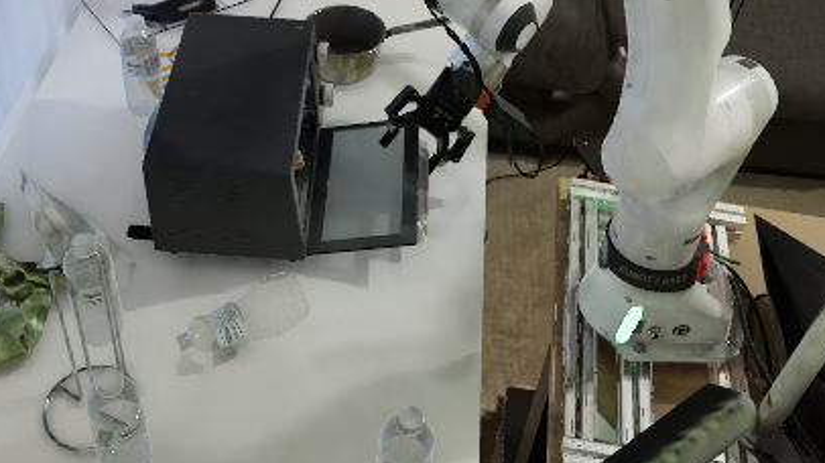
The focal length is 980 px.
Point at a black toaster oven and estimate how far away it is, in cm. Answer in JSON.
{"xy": [244, 102], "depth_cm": 143.3}
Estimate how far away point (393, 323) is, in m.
1.402
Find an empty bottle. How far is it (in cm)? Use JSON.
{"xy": [271, 317], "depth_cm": 133.2}
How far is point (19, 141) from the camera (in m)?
1.645
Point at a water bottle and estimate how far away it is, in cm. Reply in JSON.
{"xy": [118, 451], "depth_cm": 114.3}
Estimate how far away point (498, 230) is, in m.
2.533
